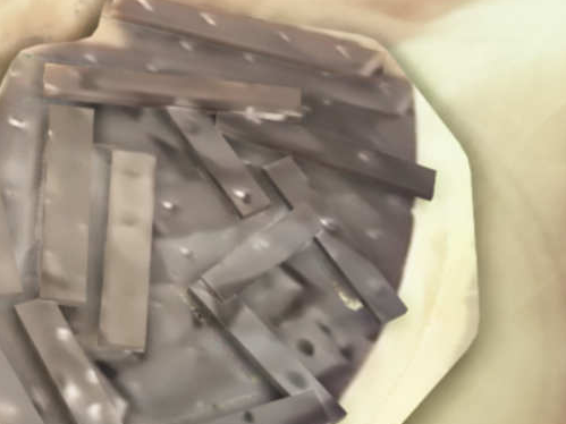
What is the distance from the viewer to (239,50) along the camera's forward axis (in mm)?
1248

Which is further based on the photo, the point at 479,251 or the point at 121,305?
the point at 479,251

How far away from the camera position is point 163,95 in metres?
1.219

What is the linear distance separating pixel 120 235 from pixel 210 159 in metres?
0.056

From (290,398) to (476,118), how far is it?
0.181 metres

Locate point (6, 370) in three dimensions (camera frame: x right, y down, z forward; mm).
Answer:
(-107, 61, 1130)

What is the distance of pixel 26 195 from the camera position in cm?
118.6

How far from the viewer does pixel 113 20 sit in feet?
4.083

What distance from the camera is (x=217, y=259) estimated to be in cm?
118.6

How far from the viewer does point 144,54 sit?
123.9 centimetres

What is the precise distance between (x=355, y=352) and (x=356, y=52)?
14.6cm

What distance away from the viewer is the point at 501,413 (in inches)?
47.10

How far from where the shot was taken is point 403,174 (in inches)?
48.34

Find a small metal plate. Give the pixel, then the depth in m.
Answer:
(290, 375), 1.158 m

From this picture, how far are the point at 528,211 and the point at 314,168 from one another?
0.321 feet

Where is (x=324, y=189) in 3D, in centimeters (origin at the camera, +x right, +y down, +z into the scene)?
(1.7, -0.9, 121.8)
